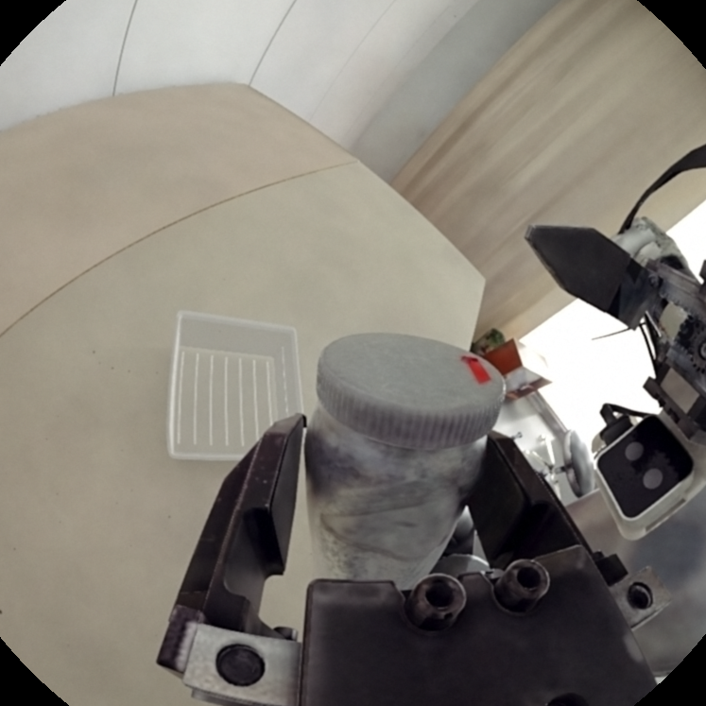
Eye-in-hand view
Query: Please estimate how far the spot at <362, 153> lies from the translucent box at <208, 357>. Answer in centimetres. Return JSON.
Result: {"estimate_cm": 179}
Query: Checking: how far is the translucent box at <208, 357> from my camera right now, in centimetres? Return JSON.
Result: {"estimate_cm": 24}
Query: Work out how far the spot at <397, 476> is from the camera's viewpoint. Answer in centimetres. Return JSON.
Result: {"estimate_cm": 6}
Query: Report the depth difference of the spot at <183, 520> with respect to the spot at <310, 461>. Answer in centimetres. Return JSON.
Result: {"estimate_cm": 10}
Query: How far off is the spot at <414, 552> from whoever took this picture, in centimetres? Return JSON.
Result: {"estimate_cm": 8}
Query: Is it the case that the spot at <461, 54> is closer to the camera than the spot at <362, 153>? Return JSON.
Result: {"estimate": true}
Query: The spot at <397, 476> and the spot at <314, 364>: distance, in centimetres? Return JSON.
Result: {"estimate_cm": 24}
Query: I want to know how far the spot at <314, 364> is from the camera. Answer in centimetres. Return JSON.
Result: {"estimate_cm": 30}
